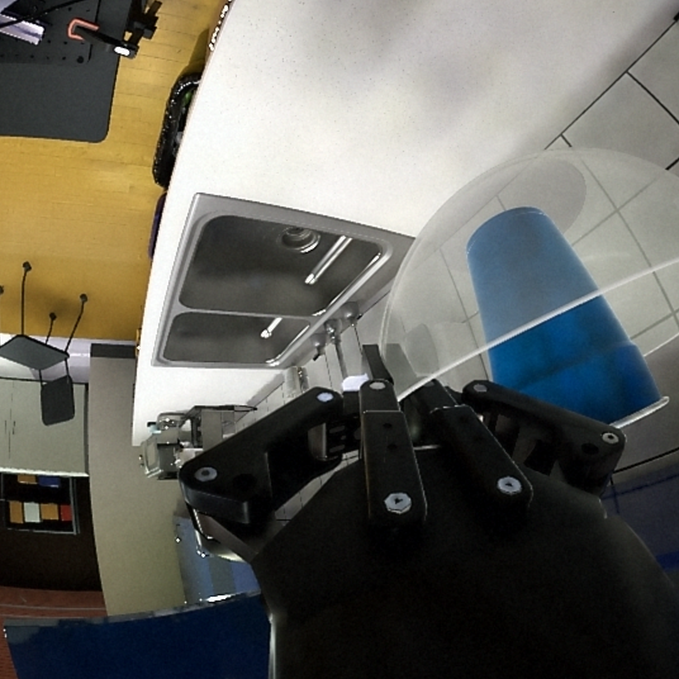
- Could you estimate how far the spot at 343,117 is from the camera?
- 0.496 meters
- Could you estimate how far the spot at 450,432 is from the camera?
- 0.093 meters
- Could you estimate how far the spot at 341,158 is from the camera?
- 0.575 meters
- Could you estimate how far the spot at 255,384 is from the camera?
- 1.594 meters
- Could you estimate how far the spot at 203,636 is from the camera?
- 0.213 meters
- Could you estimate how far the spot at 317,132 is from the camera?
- 0.514 meters
